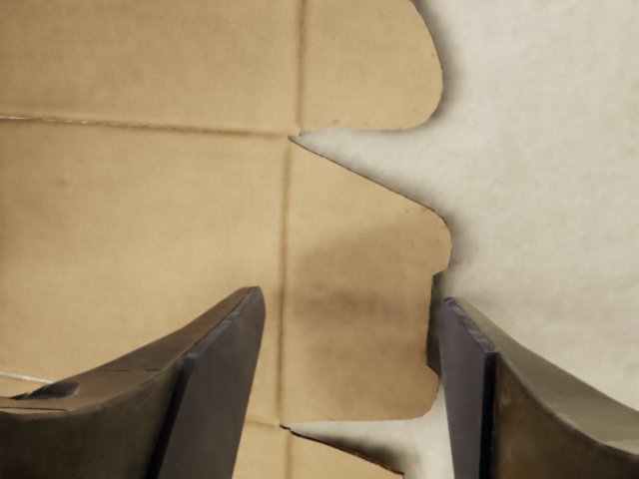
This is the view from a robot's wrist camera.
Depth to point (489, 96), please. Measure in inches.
Point (489, 96) sits about 5.6 in away.
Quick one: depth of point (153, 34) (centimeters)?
Around 15.9 cm.
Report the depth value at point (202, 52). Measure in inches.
Roughly 6.1 in from the viewpoint.
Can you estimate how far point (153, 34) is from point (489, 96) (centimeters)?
It comes to 9.4 cm.
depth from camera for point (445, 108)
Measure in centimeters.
14.6 cm, roughly.
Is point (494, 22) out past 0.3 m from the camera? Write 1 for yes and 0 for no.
0
